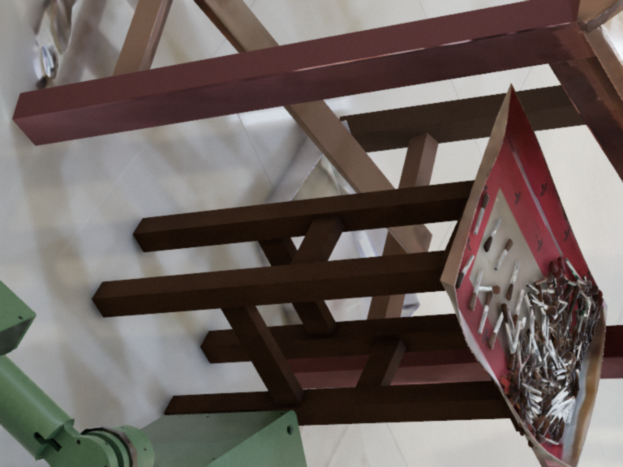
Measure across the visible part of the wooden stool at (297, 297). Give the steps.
Physical size ≈ 28.3 cm
Opposite edges: (287, 201), (312, 425)
Apparent size = √((312 − 287)² + (425 − 201)²) = 225 px
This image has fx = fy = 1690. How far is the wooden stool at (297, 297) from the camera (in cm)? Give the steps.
Distance from the camera = focal length × physical size ÷ apparent size = 1690 × 28.3 ÷ 225 = 212.6 cm
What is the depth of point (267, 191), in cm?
247.3
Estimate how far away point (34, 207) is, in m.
2.03
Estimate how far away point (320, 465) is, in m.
2.53
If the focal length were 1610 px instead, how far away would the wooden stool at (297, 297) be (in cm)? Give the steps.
Distance from the camera = focal length × physical size ÷ apparent size = 1610 × 28.3 ÷ 225 = 202.5 cm
